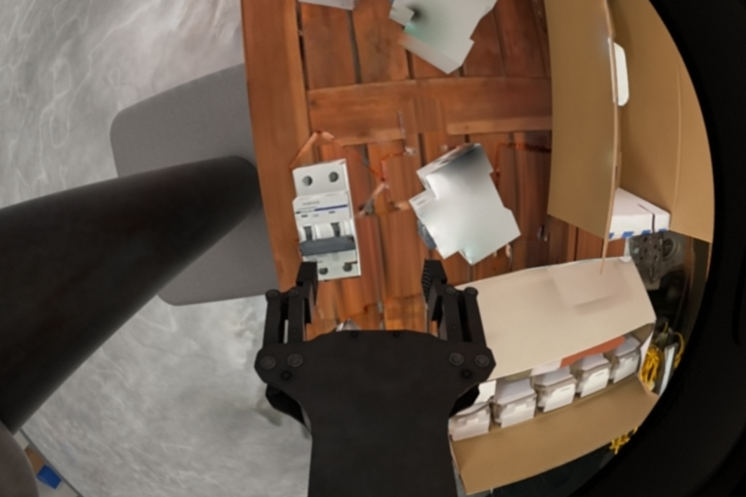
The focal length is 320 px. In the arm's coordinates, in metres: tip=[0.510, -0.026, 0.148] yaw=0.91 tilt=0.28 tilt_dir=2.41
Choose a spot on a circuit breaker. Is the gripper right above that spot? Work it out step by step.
Circuit breaker: at (333, 202)
Spot straight below the gripper: (362, 215)
Error right in the picture ~ -0.022 m
Error up in the picture ~ 0.027 m
Picture right, in the arm's axes = (cos(yaw), sin(yaw)) = (cos(0.91), sin(0.91)) = (0.614, 0.790)
Picture up, in the arm's axes = (-sin(yaw), cos(yaw)) = (-0.790, 0.614)
Move = error right * picture right + error up * picture up = -0.022 * (0.614, 0.790) + 0.027 * (-0.790, 0.614) = (-0.035, -0.001) m
Goal = tip + move = (0.510, -0.026) + (-0.035, -0.001) = (0.475, -0.027) m
Distance to move = sqrt((-0.035)**2 + (-0.001)**2) = 0.035 m
Lined up (within 0.02 m)? 0.035 >= 0.02, so no
